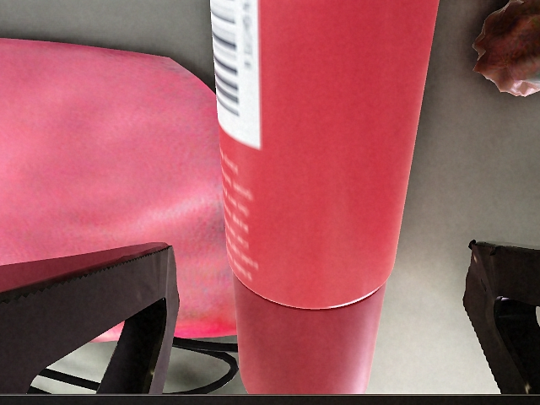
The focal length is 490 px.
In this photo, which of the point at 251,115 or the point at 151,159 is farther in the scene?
the point at 151,159

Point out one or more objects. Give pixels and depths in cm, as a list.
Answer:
- red cylinder (283,144): 7.4 cm
- black cord (220,348): 13.4 cm

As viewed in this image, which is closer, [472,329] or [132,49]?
[132,49]

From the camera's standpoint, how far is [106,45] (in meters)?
0.097

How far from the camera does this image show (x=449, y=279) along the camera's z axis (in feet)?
0.456

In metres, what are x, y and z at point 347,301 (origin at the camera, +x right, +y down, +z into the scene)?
(0.014, 0.018, 0.091)

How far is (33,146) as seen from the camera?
101 millimetres

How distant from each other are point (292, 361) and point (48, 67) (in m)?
0.075

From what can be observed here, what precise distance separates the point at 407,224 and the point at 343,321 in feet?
0.137

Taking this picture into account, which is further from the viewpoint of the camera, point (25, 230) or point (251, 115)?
point (25, 230)

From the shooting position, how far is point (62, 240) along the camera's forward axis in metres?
0.113

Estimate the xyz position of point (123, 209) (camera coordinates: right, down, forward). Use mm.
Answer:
(-33, 2, 110)

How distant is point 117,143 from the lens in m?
0.102

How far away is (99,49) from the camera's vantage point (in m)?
0.093

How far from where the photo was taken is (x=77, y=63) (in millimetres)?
93

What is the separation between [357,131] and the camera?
0.072 meters

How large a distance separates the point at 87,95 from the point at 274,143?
0.144 ft
